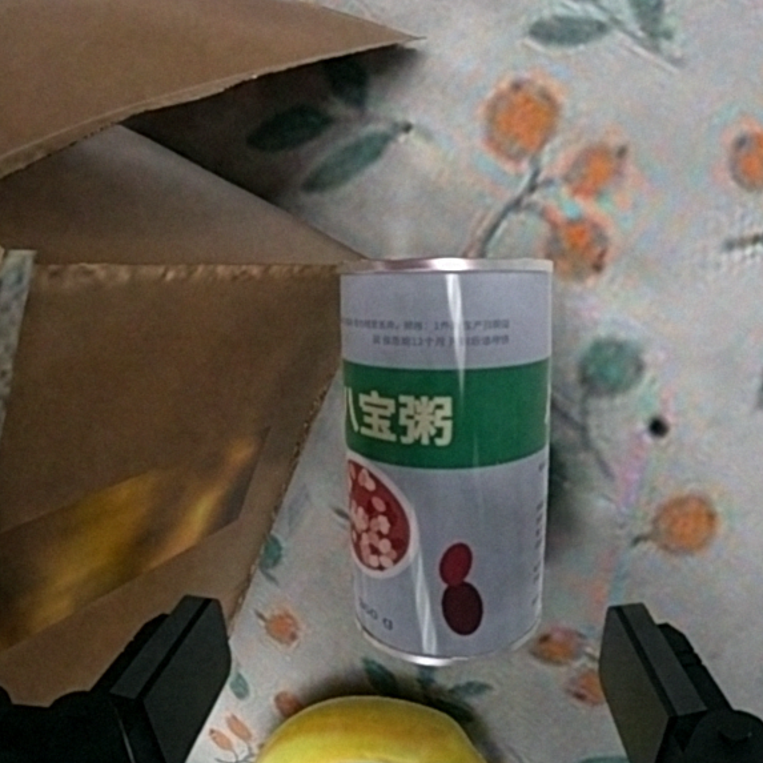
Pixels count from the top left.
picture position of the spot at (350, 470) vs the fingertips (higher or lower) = higher
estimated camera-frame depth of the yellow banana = 19.8cm
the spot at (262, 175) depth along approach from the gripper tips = 12.9cm
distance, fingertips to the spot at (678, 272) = 13.4cm
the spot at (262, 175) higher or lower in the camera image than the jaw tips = higher
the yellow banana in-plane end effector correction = left 4.4cm, down 13.3cm
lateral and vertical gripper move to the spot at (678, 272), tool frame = right 8.4cm, up 7.7cm
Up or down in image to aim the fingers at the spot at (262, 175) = up
